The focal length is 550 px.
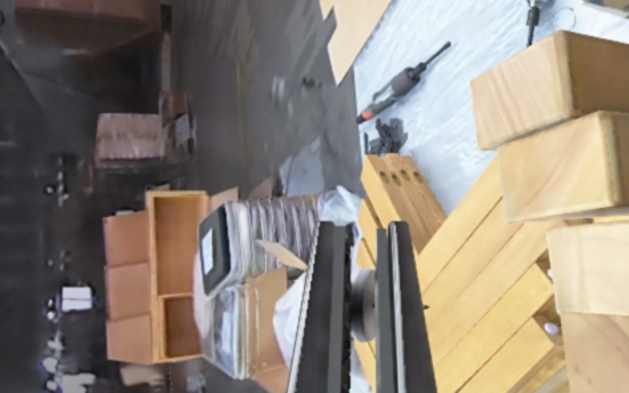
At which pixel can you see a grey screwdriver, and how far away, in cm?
(408, 80), 105.6 cm

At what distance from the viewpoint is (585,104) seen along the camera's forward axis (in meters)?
0.155

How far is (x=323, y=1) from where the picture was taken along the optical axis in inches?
58.89

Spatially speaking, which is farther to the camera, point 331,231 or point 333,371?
point 331,231

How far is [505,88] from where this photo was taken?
0.584 ft

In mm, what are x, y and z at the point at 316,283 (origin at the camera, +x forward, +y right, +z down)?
(97, 1, 15)

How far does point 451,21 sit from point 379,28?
27.5cm

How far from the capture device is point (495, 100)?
0.183 m

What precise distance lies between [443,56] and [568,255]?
2.973ft

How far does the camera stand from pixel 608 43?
16.4cm

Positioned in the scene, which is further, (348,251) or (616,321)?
(616,321)

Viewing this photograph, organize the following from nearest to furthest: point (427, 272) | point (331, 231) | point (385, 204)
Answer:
1. point (331, 231)
2. point (427, 272)
3. point (385, 204)

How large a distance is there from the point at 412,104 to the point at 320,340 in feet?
3.457

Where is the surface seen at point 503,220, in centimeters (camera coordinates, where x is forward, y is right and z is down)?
(70.1, 24.9, 3.1)

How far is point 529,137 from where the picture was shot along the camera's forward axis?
168mm

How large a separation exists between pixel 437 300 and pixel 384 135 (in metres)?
0.432

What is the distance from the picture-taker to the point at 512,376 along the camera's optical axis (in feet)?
2.253

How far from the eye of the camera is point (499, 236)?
70.8cm
